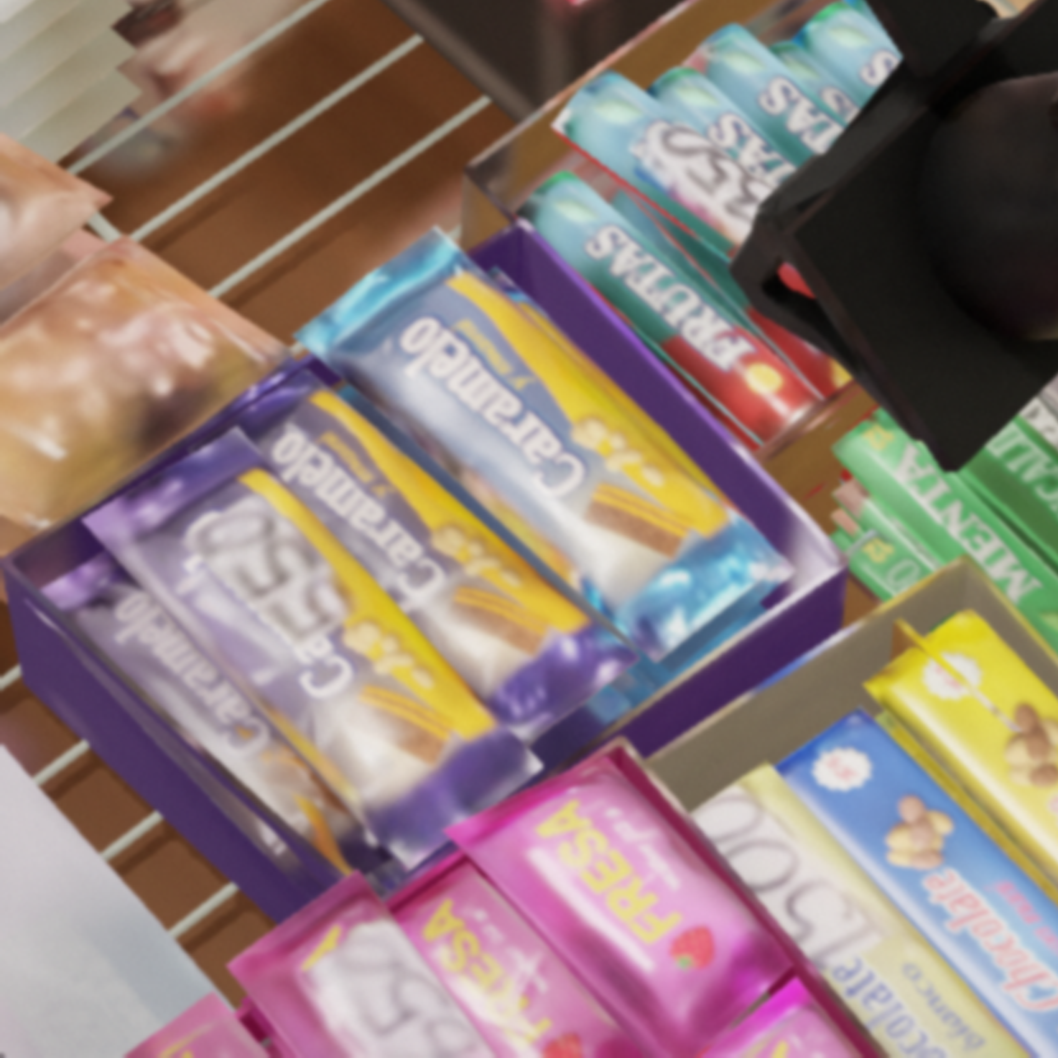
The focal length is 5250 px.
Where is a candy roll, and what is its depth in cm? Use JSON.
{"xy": [620, 136], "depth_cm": 126.0}
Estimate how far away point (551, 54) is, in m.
1.299
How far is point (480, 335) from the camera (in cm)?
121.7
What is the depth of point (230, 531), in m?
1.181
